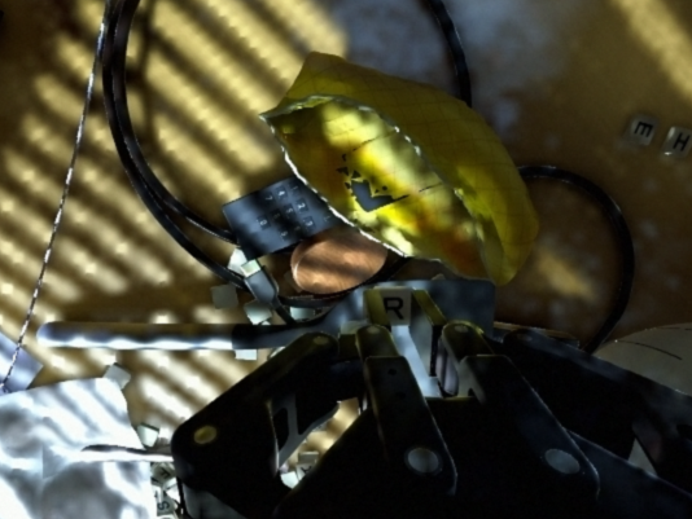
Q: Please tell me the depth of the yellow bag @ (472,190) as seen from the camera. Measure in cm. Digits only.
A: 24.4
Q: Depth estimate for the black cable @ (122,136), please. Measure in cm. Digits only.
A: 24.8
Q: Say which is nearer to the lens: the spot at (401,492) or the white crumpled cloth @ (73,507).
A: spot at (401,492)
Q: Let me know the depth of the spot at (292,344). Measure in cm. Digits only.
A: 11.5
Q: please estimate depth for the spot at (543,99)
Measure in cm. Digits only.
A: 26.9
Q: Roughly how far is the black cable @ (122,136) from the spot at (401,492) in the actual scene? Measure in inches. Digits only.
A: 11.0
